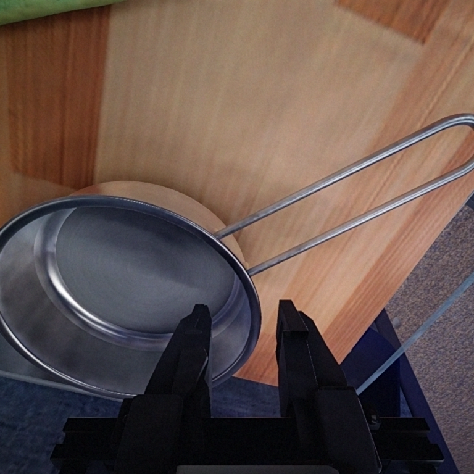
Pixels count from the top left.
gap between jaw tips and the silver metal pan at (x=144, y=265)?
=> Distance is 2.0 inches.
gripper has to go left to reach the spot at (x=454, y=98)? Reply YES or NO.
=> NO
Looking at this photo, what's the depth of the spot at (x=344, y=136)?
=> Looks like 4.2 inches.
